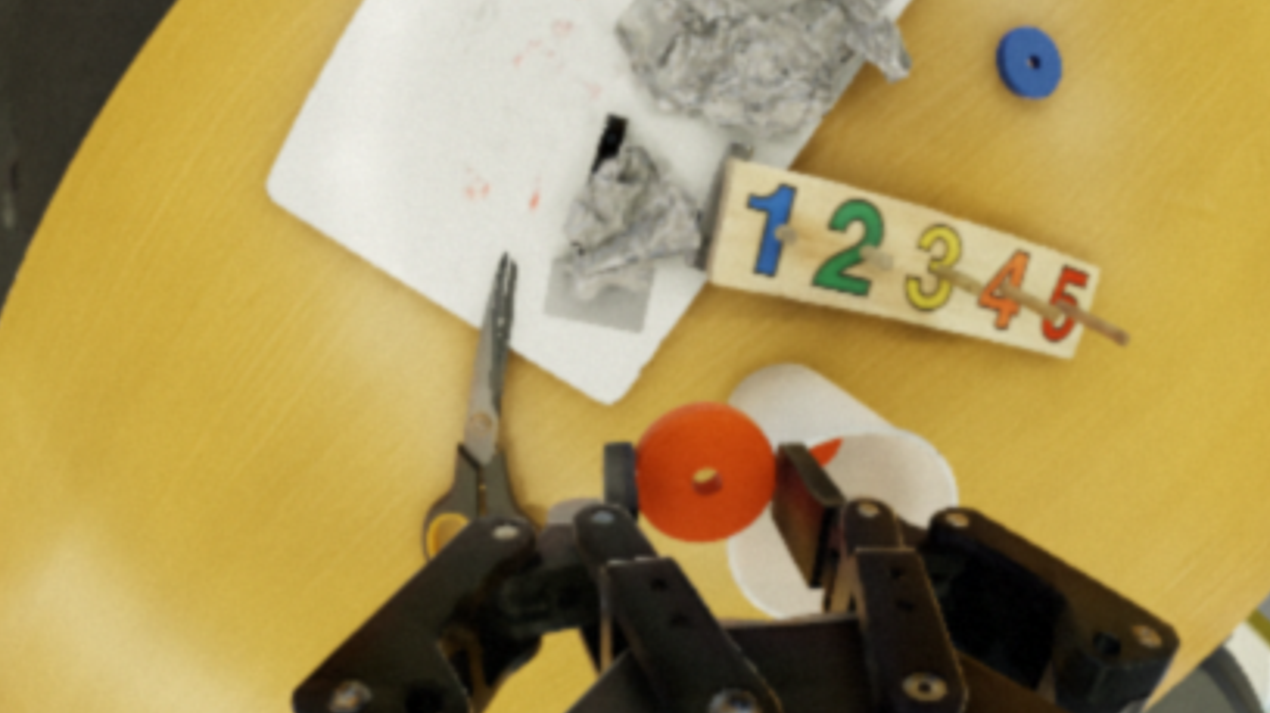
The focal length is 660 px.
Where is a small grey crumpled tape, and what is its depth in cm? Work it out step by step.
Location: (630, 244)
Endpoints: (575, 295), (670, 177)
Size in the image = √((670 − 575)² + (295 − 177)²) = 151 px
Actual size ≈ 6.4 cm
Depth = focal length × actual size / size in the image = 660 × 6.4 / 151 = 28.0 cm
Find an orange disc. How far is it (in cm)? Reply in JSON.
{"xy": [664, 471], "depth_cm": 16.3}
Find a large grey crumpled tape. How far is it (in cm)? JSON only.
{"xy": [733, 88], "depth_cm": 25.6}
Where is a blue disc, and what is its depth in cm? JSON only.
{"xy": [1028, 66], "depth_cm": 25.9}
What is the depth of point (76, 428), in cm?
30.6
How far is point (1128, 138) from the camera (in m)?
0.282
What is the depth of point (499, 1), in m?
0.242
